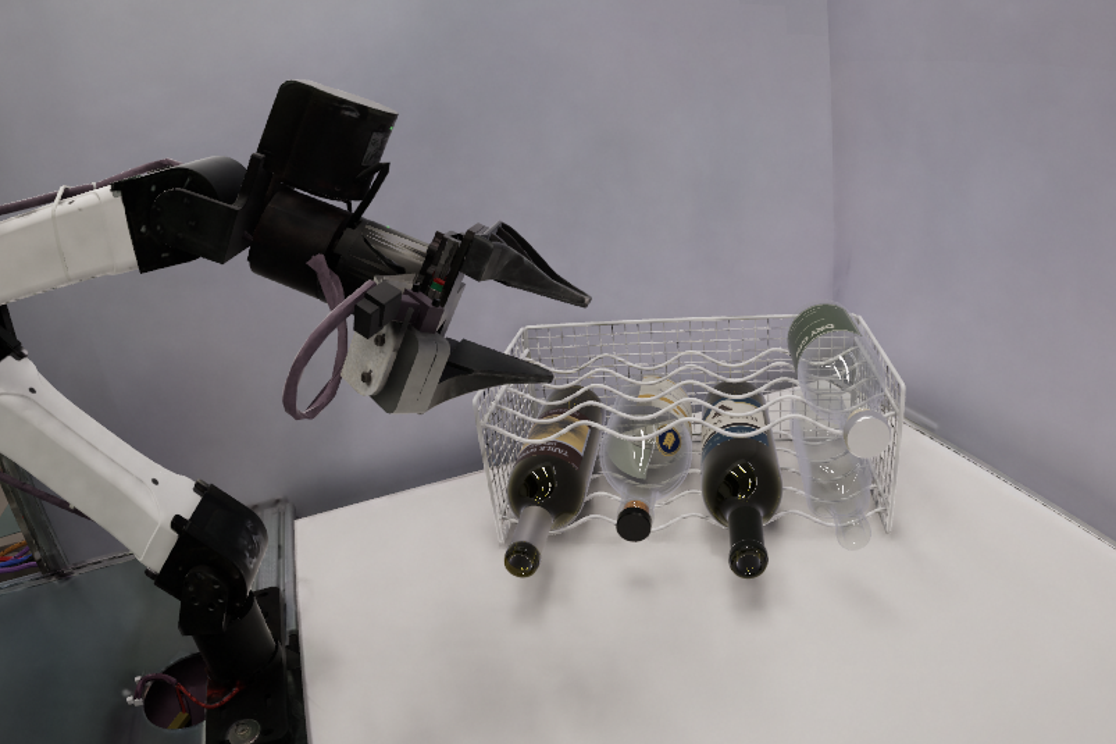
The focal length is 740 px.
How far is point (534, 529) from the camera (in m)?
0.609
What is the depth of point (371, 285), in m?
0.315
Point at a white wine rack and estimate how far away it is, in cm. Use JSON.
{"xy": [478, 423], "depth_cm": 63.7}
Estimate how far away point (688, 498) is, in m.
0.751
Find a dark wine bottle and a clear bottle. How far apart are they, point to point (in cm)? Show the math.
Dark wine bottle: at (538, 481), depth ≈ 65.2 cm
Clear bottle: at (822, 348), depth ≈ 61.4 cm
Difference in the image plane ≈ 27.1 cm
Depth difference = 65.2 − 61.4 = 3.8 cm
Distance = √(difference in the image plane² + depth difference²) = √(27.1² + 3.8²) = 27.4 cm
